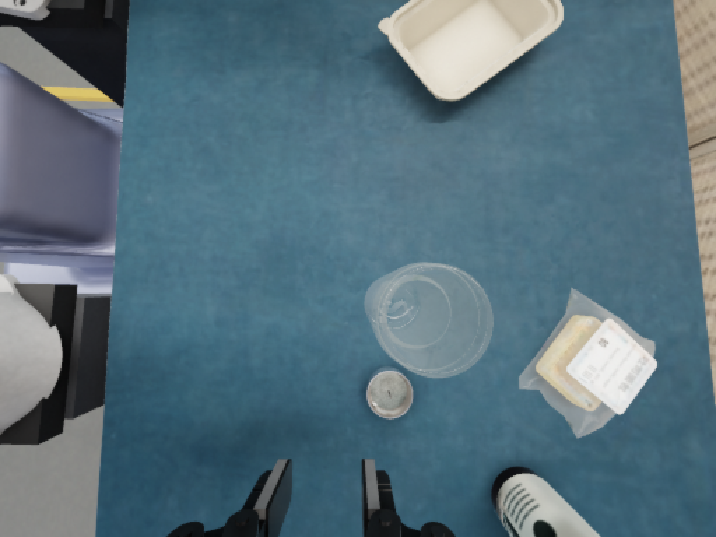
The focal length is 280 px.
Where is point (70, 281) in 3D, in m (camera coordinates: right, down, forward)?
(-0.710, 0.033, 0.680)

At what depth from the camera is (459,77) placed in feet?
1.153

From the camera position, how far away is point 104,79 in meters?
0.463

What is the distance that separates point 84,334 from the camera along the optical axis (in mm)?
330

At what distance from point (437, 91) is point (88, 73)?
562 mm

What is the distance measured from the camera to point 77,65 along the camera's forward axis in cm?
43.5

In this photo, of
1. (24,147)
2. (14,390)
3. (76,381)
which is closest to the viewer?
(14,390)

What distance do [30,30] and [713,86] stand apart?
1.071 metres

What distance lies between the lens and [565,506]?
10.07 inches

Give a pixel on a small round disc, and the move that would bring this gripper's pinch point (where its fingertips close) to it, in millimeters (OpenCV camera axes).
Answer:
(388, 381), offset (51, 16, 171)

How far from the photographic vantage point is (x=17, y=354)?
0.891ft

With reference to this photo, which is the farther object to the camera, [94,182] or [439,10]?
[94,182]

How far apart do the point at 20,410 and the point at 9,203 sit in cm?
24.2

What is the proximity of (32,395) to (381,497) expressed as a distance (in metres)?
0.385

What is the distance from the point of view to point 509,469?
311mm

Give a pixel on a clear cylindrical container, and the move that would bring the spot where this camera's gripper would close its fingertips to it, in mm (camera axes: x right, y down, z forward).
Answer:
(416, 319), offset (80, -56, 158)

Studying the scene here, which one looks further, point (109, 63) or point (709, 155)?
point (709, 155)

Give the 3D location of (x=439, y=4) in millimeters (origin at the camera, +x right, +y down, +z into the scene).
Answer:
(98, -317, 332)

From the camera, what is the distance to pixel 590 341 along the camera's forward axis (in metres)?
0.282
